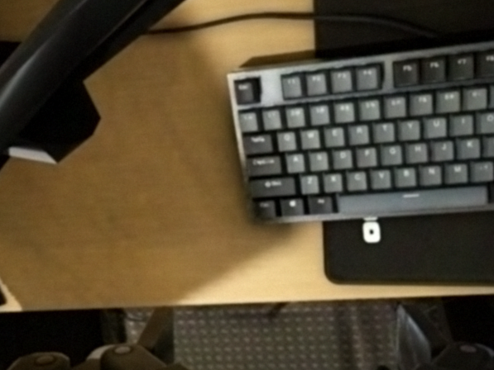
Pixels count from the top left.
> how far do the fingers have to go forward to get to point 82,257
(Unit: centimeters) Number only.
34.0
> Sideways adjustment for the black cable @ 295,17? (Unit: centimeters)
2.1 right
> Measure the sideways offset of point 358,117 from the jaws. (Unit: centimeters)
7.2 right
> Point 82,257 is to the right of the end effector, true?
Nope.
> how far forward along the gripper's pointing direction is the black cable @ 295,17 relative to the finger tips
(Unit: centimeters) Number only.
26.6
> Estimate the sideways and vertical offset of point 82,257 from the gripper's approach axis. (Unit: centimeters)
18.1 left and 6.3 down
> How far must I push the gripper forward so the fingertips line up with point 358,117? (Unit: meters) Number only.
0.255
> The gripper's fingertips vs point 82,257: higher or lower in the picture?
Lower.
